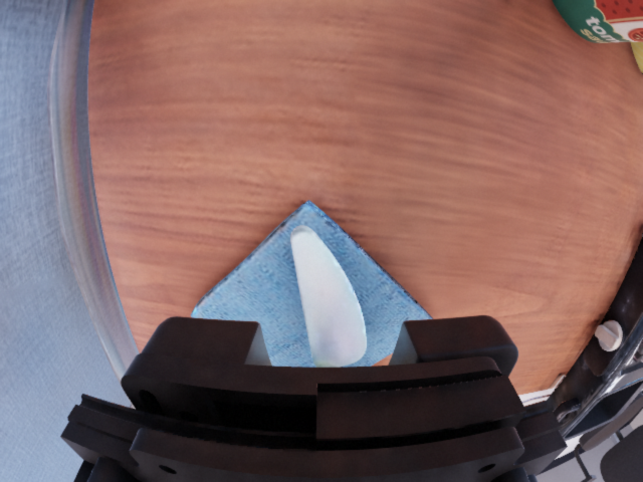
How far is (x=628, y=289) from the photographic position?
0.155 meters

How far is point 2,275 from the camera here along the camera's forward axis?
12.0cm

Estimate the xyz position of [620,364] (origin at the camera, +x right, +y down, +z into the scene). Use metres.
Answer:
(0.256, 0.105, 0.152)

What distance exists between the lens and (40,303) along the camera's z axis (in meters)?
0.166

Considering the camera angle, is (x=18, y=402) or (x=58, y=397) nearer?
(x=18, y=402)

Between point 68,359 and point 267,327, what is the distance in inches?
9.25

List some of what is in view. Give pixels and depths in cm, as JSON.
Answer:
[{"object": "toy knife", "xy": [348, 337], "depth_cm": 13.3}]

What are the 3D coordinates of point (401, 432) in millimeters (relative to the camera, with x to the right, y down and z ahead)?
(10, 23, 31)

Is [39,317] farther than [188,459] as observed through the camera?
Yes

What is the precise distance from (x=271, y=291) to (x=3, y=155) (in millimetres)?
188

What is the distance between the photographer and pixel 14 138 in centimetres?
10.8

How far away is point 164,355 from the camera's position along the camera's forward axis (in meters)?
0.040

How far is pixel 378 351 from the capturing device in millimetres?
176

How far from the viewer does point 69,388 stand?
21.1cm

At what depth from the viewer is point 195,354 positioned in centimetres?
4.2

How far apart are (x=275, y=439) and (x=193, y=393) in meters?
0.013

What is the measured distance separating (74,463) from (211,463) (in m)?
0.409

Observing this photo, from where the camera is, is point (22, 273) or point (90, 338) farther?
point (90, 338)
